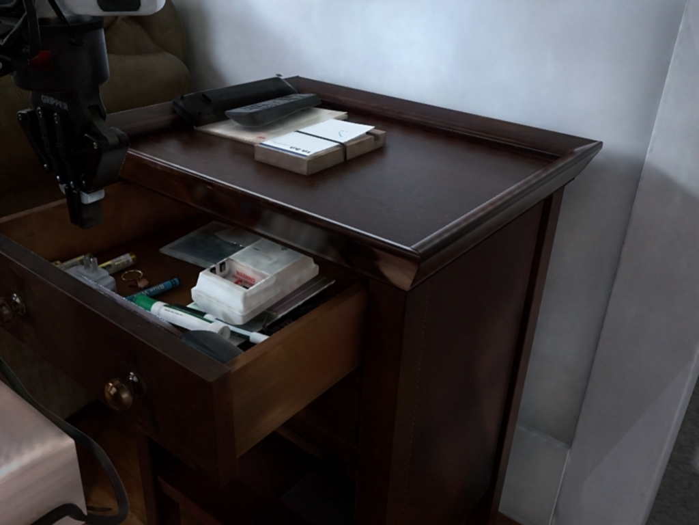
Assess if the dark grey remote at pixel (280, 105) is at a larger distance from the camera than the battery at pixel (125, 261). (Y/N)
Y
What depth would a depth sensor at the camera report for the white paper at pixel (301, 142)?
0.770m
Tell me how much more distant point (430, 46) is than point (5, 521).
0.689m
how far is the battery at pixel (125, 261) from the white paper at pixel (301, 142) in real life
0.244m
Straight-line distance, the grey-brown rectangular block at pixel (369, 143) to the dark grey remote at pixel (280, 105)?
0.150m
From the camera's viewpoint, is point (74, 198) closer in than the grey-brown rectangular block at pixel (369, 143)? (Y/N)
Y
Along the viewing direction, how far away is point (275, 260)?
0.674m
